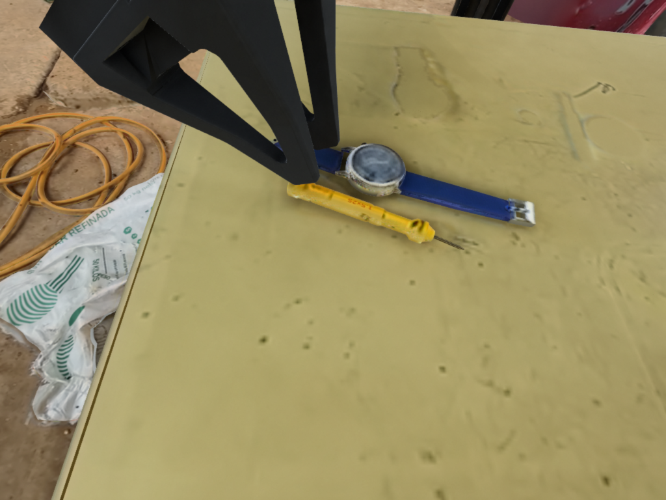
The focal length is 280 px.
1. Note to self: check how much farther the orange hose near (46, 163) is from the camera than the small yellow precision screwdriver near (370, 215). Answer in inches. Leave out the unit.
30.3
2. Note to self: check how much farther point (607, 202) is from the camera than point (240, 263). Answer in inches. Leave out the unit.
1.5
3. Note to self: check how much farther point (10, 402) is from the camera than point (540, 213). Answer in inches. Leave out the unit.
19.3
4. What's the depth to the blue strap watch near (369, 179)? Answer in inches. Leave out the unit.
6.1
